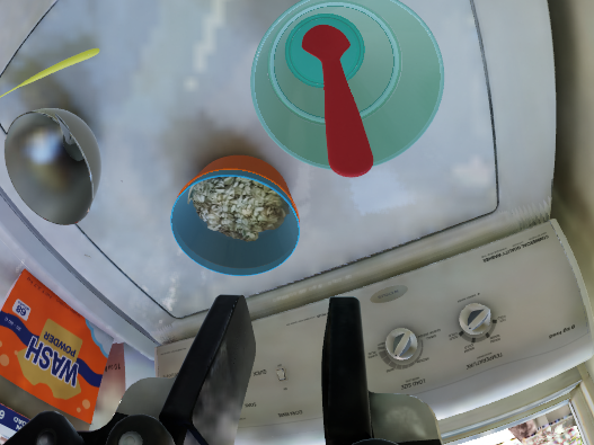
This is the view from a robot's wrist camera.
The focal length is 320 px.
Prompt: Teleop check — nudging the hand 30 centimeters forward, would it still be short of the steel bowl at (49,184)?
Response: No

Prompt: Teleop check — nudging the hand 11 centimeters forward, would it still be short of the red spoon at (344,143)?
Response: No

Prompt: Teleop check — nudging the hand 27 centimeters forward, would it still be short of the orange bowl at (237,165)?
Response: No

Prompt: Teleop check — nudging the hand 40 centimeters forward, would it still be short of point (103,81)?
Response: No

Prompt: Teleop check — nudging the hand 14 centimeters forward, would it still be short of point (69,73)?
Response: Yes

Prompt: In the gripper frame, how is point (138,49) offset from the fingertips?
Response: Left 16.1 centimeters, up 11.1 centimeters, forward 19.3 centimeters

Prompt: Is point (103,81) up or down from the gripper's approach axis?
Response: Up

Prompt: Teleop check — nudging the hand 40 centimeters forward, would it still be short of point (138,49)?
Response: No

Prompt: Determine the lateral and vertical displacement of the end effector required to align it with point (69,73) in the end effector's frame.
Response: Left 24.7 centimeters, up 10.9 centimeters

